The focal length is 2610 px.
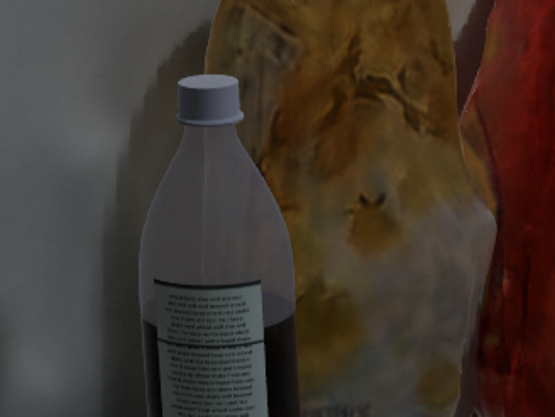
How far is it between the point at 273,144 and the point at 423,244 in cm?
10.3

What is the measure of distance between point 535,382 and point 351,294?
0.353ft

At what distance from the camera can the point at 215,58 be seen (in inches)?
52.62

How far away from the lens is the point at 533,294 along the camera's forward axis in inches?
54.33

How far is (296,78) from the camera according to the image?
1316mm

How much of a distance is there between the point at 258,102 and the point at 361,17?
7.0 cm

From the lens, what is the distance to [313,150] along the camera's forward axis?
1.33 meters

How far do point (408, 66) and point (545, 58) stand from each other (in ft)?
0.32

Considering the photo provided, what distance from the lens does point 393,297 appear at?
1367mm

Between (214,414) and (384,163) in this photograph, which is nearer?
(214,414)

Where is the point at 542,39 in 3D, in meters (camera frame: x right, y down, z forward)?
(0.143, -0.091, 1.411)

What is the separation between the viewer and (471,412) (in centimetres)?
141.7

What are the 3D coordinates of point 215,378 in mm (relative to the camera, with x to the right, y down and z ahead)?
(-30, 82, 1257)

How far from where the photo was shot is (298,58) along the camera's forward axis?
131.5 centimetres

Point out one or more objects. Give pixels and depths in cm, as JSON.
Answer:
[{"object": "plastic bottle", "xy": [197, 311], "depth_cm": 124.9}]

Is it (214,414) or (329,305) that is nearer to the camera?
(214,414)

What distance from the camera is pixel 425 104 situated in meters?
1.35
